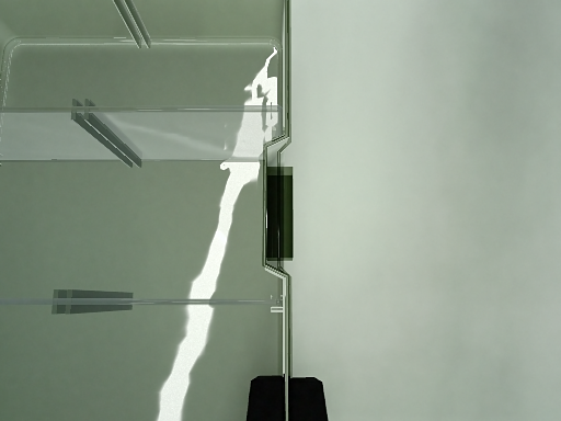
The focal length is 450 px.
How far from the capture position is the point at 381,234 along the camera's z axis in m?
0.165

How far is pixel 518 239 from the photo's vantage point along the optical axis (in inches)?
6.50

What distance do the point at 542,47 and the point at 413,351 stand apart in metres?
0.130

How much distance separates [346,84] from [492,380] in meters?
0.120

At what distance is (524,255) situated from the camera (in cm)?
16.4

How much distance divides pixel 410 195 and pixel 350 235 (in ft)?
0.090

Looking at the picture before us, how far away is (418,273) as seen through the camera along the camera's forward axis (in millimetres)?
163

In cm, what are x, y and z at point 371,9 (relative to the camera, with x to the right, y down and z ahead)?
(3.7, -8.2, 18.3)

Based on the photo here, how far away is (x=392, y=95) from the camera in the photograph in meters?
0.176

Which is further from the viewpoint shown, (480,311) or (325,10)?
(325,10)

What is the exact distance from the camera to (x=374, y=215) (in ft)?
0.547

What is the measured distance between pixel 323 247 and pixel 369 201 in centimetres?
2.5

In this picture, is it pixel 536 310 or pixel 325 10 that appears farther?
pixel 325 10

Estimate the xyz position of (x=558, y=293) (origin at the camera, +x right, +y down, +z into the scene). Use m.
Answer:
(0.099, 0.030, 0.161)

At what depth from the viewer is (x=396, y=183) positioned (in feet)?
0.555

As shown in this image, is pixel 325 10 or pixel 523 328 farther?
pixel 325 10

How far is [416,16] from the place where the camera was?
183 mm
